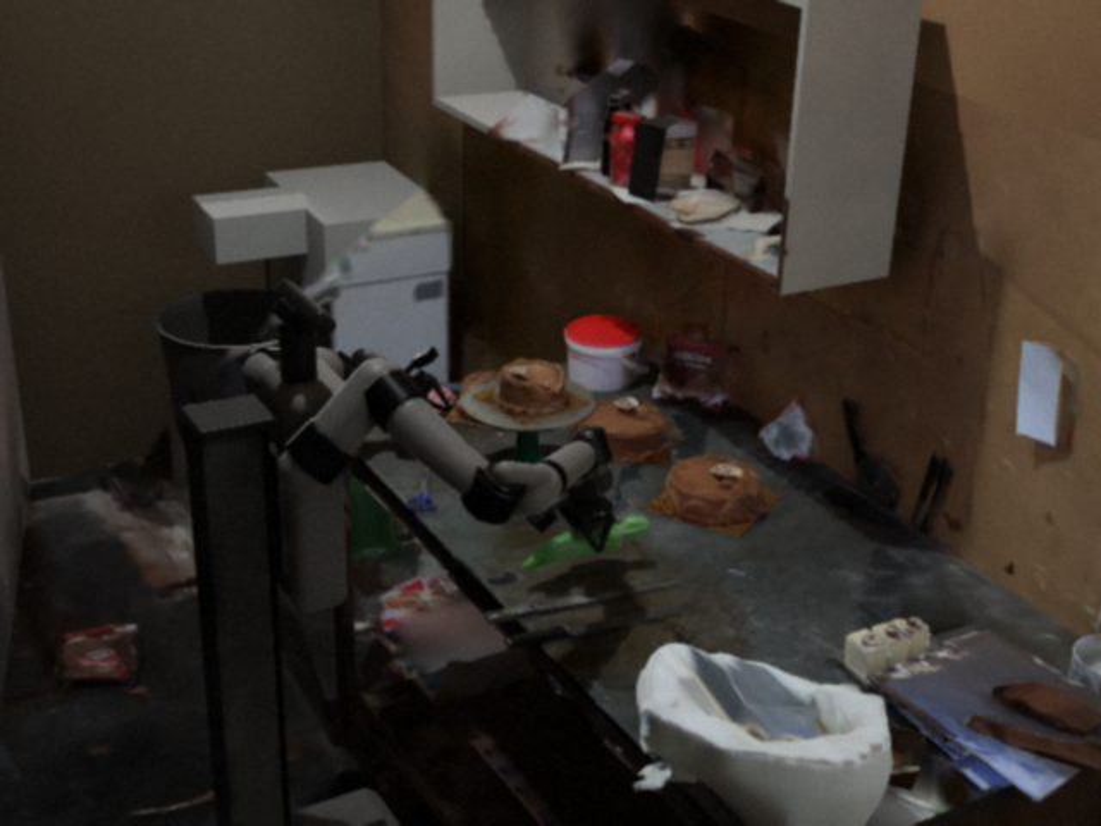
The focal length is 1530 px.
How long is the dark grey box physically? 19 centimetres
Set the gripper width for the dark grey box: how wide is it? 13 centimetres
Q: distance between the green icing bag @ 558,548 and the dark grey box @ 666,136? 92 centimetres
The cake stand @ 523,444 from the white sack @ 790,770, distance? 121 centimetres
